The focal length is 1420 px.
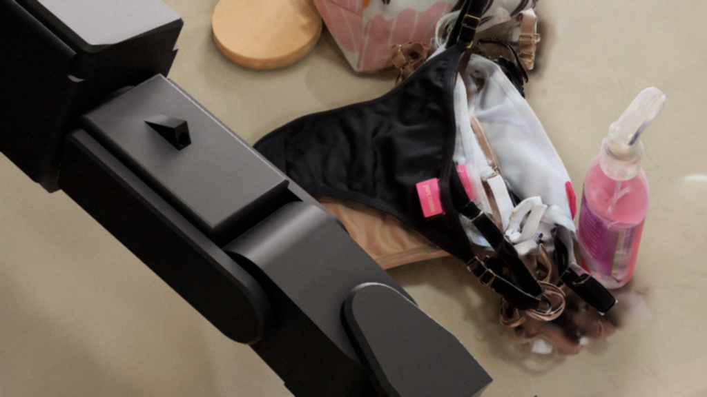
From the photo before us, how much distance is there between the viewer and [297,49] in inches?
44.97

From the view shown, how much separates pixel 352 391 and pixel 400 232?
29.8 cm

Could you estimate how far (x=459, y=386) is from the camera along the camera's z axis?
0.705 m

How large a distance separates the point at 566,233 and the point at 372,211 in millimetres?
140

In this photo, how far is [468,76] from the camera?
110.1cm

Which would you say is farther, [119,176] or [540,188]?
[540,188]

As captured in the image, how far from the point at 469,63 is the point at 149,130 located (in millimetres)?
393

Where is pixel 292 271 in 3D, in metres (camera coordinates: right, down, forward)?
(-0.031, 0.037, 0.720)

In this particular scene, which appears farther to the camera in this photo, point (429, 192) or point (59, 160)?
point (429, 192)

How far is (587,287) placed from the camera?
960 millimetres

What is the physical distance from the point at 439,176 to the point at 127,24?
1.050 ft

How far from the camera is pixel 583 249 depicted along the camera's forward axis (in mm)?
998

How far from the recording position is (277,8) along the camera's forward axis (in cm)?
116.9

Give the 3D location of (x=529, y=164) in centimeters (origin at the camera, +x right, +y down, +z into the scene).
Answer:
(12.6, -2.5, 101.7)

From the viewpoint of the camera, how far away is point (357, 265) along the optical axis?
0.738 m

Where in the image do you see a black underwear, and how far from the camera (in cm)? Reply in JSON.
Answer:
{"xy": [385, 165], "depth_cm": 102.8}

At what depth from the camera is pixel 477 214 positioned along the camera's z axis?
38.96 inches

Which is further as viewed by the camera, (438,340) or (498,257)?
(498,257)
